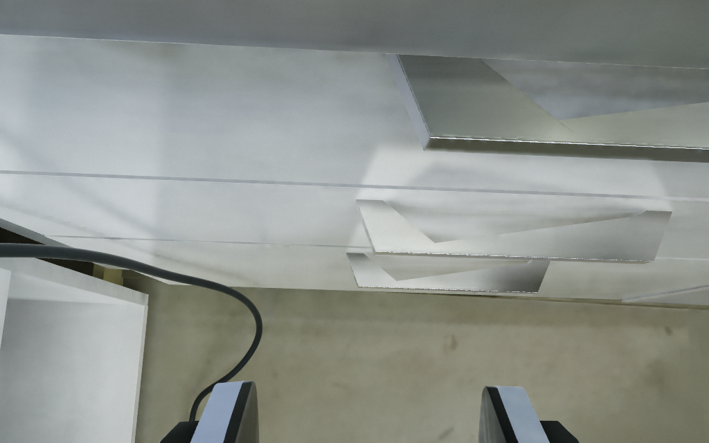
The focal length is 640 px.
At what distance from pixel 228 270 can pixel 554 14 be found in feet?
1.995

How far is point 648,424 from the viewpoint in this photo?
0.942 metres

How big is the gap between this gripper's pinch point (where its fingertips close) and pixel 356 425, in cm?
84.6

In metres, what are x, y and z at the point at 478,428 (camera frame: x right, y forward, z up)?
(0.181, 0.931, -0.304)

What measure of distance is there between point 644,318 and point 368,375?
0.433 metres

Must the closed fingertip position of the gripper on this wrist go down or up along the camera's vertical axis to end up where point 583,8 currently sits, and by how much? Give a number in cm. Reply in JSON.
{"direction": "up", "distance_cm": 7.3}

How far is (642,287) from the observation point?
0.732m

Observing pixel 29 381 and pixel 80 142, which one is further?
pixel 29 381

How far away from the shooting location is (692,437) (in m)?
0.941

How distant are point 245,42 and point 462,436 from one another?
0.896 metres

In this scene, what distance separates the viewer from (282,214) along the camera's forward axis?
388 millimetres

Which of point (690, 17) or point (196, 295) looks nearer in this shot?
point (690, 17)

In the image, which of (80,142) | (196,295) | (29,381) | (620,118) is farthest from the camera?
(196,295)

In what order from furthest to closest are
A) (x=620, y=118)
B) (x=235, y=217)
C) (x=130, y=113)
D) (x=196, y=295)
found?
1. (x=196, y=295)
2. (x=235, y=217)
3. (x=130, y=113)
4. (x=620, y=118)

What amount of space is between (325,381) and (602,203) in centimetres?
67.2

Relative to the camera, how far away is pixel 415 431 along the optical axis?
3.040 feet

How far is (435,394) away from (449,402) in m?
0.023

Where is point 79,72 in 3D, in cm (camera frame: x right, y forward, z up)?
(-8.3, 19.1, 4.5)

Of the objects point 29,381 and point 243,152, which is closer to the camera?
point 243,152

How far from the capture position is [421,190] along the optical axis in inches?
12.48

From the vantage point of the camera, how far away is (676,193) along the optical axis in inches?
12.25

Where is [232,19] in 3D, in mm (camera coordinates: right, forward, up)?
(-22, 113, 36)

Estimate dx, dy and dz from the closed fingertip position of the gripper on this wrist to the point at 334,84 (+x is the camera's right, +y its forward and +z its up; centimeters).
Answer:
(-0.9, 7.4, 7.9)

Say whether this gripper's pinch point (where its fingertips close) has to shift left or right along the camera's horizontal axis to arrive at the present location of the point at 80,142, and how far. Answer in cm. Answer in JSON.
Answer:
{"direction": "left", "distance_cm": 11.4}

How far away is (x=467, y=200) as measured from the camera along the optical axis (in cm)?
33.5

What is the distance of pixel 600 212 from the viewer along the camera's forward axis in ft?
1.166

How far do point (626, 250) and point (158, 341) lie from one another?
75.7cm
